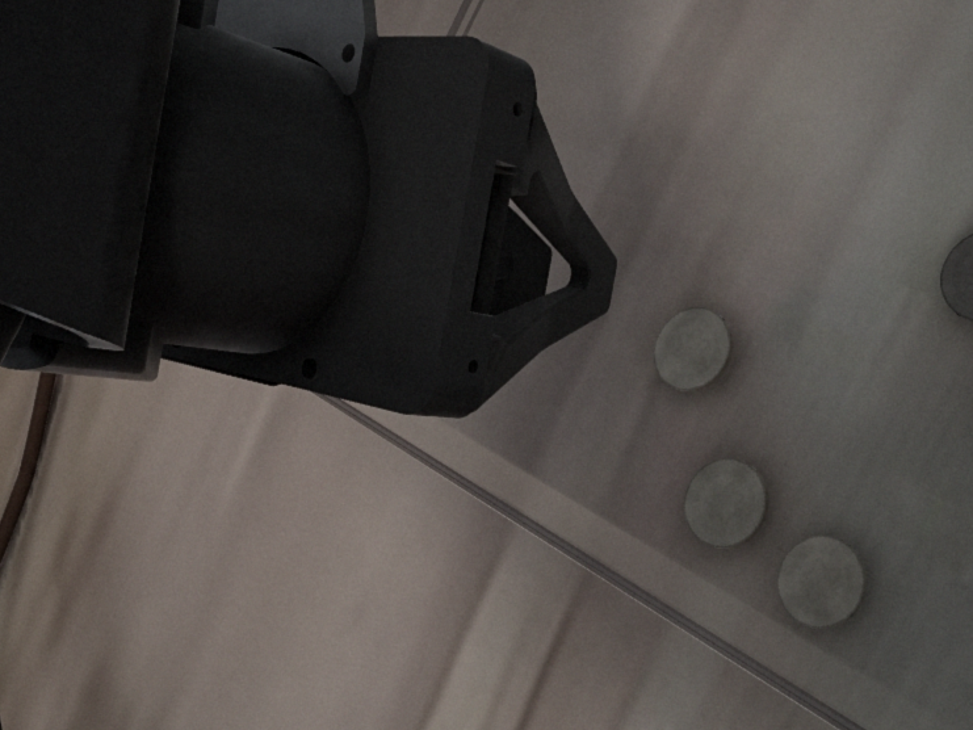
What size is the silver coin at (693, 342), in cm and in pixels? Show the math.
Physical size ≈ 2.5 cm
Opposite edges: (693, 307), (693, 391)
Apparent size = 391 - 307 = 84 px
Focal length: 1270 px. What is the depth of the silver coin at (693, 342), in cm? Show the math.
Depth = focal length * physical size / apparent size = 1270 * 2.5 / 84 = 37.8 cm
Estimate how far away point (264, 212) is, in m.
0.207
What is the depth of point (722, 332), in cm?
36.0
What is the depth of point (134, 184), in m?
0.179
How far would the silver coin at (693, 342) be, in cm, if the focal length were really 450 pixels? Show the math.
Depth = focal length * physical size / apparent size = 450 * 2.5 / 84 = 13.4 cm
